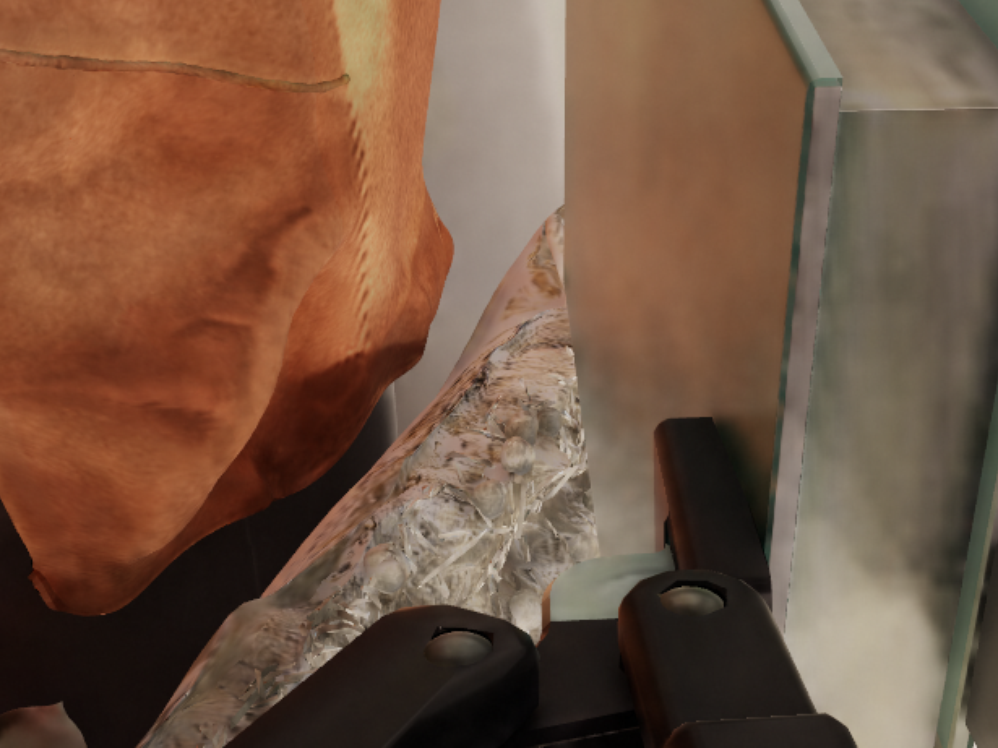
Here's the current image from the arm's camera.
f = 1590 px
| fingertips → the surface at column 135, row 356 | 23.7 cm |
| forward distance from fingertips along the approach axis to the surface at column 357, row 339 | 28.7 cm |
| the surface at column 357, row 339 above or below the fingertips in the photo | above |
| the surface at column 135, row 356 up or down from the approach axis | down |
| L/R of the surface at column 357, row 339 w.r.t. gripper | left |
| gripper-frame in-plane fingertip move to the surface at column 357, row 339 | 7.9 cm left, 8.6 cm down |
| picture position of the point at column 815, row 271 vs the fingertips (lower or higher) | higher |
